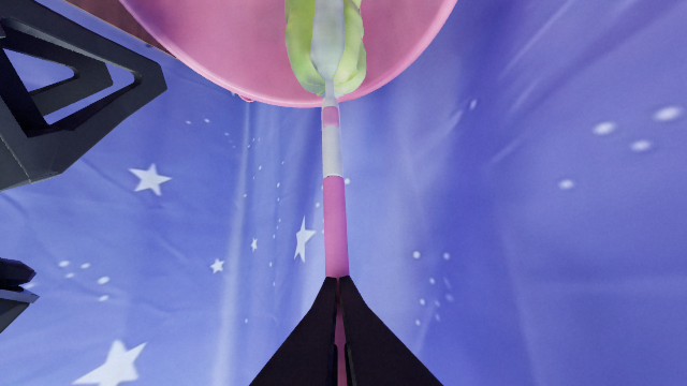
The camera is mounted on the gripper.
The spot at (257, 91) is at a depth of 20.5 centimetres.
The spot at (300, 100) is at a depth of 21.8 centimetres.
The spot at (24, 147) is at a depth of 7.5 centimetres.
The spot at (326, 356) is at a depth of 5.0 centimetres.
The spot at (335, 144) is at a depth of 11.3 centimetres.
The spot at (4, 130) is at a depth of 7.1 centimetres.
